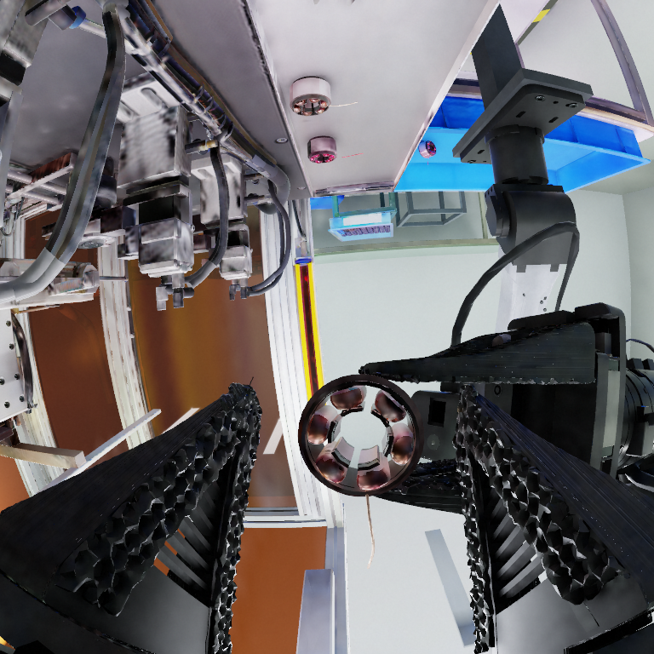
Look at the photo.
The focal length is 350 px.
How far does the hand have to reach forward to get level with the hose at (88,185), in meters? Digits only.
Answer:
0.020
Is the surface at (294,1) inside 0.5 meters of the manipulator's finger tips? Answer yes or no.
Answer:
yes
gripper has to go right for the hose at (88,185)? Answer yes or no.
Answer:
no
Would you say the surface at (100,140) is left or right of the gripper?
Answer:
left
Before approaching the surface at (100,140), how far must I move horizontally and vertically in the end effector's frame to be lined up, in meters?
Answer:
0.084 to the left; 0.083 up
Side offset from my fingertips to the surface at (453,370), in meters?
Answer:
0.030 to the right
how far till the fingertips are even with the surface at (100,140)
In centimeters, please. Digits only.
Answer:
2.4
